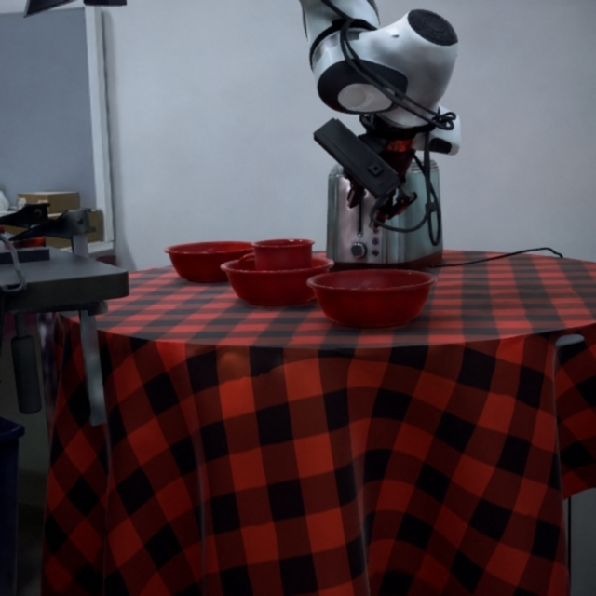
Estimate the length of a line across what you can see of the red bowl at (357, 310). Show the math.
Physical span: about 13.6 cm
Opposite edges: (316, 298), (427, 298)
Apparent span = 427 - 316 = 111 px
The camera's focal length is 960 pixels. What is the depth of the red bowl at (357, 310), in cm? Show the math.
Distance = focal length * physical span / apparent span = 960 * 13.6 / 111 = 117.6 cm
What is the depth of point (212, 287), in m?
1.542
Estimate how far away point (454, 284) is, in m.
1.483
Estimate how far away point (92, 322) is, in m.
1.146
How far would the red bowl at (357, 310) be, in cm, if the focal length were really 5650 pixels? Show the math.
Distance = focal length * physical span / apparent span = 5650 * 13.6 / 111 = 692.3 cm
